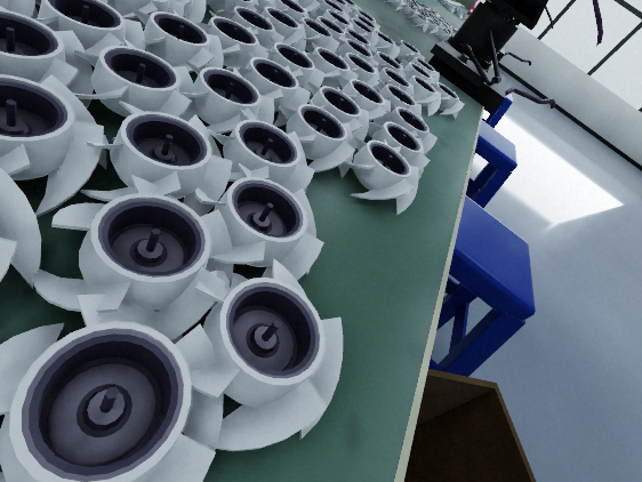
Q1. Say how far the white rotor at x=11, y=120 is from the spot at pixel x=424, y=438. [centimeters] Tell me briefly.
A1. Looks like 61.6 cm.

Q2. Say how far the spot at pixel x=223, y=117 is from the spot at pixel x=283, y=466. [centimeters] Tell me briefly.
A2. Looks like 11.2 cm.

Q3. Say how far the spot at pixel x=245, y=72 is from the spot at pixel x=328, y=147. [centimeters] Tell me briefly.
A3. Looks like 5.3 cm.

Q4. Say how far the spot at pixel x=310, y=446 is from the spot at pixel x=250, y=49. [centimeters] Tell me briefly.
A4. Looks like 17.1 cm.

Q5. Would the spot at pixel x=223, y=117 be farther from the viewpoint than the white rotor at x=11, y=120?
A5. yes

